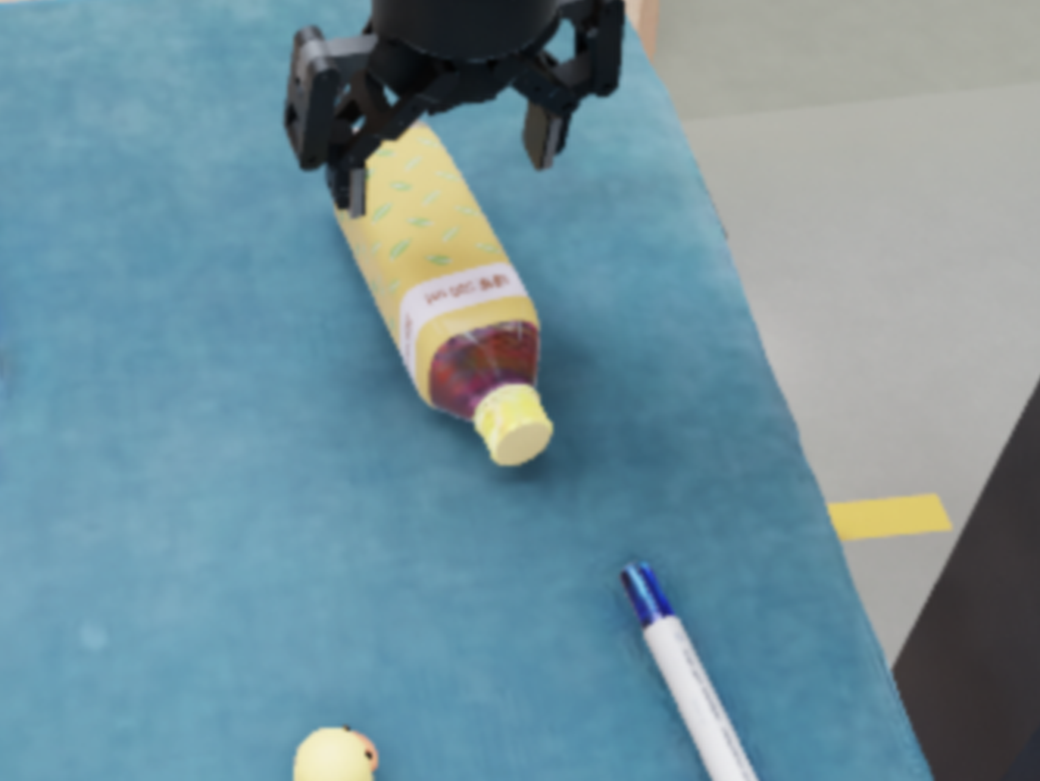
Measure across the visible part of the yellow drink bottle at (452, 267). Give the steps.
Real size ≈ 7.0 cm
Edge pixels: (378, 305), (499, 244)
Size in the image = √((499 − 378)² + (305 − 244)²) = 136 px
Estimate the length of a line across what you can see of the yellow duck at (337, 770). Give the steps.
Real size ≈ 3.1 cm
Edge pixels: (296, 762), (371, 777)
Size in the image = √((371 − 296)² + (777 − 762)²) = 76 px
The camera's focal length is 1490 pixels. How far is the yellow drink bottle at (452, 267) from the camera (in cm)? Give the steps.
Depth = focal length × real size / size in the image = 1490 × 7.0 / 136 = 76.7 cm
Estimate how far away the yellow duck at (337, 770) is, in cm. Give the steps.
Depth = focal length × real size / size in the image = 1490 × 3.1 / 76 = 60.8 cm
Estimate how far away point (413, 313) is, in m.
0.71
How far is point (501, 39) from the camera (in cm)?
56.8
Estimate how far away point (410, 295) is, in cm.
71.5
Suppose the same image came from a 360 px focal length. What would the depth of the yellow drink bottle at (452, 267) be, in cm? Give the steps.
Depth = focal length × real size / size in the image = 360 × 7.0 / 136 = 18.5 cm
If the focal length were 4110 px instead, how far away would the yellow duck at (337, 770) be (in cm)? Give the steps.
Depth = focal length × real size / size in the image = 4110 × 3.1 / 76 = 167.6 cm
